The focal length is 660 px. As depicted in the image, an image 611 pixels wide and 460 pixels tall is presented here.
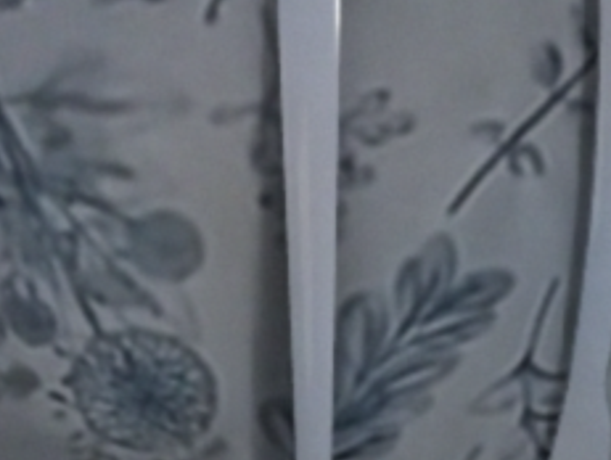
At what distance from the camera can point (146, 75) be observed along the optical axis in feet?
0.357

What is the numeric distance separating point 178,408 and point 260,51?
70 mm

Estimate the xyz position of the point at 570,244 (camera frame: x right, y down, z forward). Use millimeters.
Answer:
(50, 3, 117)

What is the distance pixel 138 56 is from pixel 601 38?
8.1 cm

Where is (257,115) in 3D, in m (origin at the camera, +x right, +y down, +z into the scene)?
(-0.008, -0.020, 0.111)

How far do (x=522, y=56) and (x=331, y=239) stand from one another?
0.046m

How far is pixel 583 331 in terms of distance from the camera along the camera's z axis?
0.118 m

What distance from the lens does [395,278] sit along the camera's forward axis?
0.389 feet

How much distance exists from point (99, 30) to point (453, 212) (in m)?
0.070

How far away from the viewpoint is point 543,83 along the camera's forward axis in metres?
0.109

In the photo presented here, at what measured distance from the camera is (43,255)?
117mm

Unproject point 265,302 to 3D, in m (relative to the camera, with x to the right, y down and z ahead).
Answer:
(-0.007, 0.013, 0.120)

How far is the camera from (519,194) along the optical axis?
0.376ft

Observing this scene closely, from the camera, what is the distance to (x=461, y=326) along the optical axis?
12.1 cm

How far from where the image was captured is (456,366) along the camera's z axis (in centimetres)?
12.4

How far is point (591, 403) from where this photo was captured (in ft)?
0.402

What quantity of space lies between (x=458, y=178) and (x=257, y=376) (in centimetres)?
5.3
